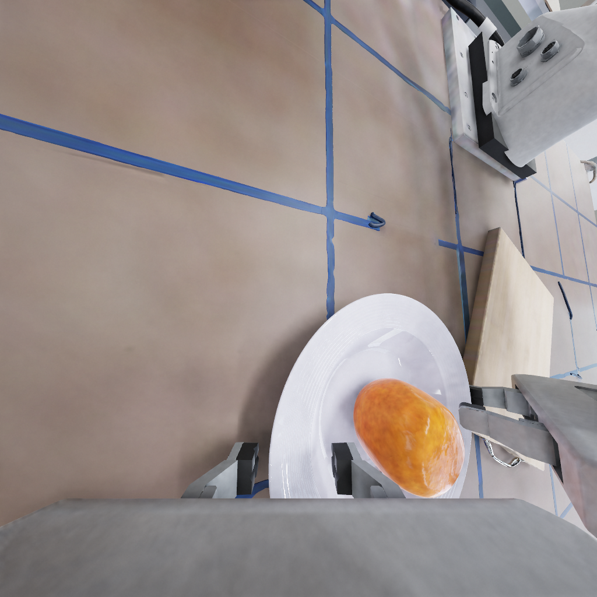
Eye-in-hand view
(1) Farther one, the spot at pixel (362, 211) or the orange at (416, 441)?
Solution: spot at pixel (362, 211)
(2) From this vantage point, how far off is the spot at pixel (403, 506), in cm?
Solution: 7
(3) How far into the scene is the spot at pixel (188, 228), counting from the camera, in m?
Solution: 0.14
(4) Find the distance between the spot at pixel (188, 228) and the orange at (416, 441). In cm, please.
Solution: 21
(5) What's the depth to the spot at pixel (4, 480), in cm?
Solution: 9
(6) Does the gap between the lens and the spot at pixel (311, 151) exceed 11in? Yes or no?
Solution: no
